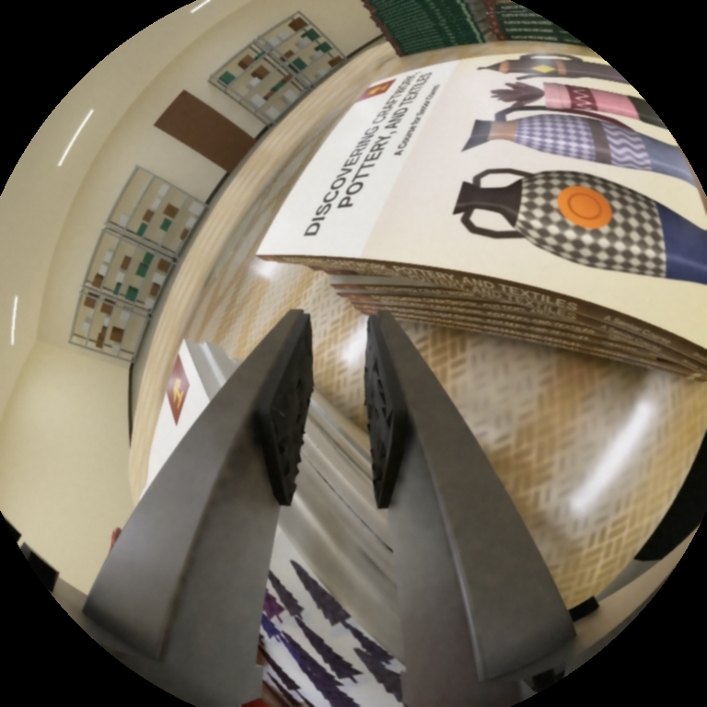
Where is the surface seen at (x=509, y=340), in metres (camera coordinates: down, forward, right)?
(-0.009, 0.153, 0.102)

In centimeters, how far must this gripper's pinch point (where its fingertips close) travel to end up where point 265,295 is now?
29.2

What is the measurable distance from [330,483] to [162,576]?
10.7cm

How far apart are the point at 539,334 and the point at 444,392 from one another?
132 millimetres

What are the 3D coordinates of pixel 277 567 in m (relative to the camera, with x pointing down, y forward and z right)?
(0.070, 0.065, -0.025)

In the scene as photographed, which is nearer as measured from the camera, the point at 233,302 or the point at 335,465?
the point at 335,465

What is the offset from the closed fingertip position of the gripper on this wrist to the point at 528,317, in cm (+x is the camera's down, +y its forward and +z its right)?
(-1.9, 4.1, 9.7)

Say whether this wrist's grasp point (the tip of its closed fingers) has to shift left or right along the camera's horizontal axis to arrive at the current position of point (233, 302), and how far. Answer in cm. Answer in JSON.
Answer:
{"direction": "left", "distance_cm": 18.8}

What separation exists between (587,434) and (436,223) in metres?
0.14

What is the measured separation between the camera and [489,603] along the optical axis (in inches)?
0.43

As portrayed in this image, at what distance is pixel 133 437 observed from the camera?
2.342 ft

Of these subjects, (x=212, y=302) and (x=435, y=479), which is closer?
(x=435, y=479)

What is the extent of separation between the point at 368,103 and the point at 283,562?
0.28 meters

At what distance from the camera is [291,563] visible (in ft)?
0.20

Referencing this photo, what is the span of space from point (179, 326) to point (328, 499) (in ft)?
2.08

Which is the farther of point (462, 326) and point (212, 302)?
point (212, 302)

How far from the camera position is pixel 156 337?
2.402 feet

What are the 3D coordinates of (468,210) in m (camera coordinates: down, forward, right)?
(-0.049, 0.076, 0.039)

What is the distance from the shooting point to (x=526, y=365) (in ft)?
0.47

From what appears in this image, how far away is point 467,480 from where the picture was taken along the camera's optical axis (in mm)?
22

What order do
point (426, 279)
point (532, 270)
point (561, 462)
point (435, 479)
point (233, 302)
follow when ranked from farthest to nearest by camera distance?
1. point (233, 302)
2. point (561, 462)
3. point (426, 279)
4. point (532, 270)
5. point (435, 479)

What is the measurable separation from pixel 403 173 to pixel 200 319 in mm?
498

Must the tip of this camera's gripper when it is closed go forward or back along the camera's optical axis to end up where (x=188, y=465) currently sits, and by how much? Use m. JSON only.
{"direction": "back", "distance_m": 0.056}

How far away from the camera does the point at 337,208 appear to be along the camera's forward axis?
0.12 m

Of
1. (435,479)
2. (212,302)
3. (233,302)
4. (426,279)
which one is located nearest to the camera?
(435,479)

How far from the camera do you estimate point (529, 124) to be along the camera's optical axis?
0.07 meters

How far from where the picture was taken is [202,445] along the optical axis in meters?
0.03
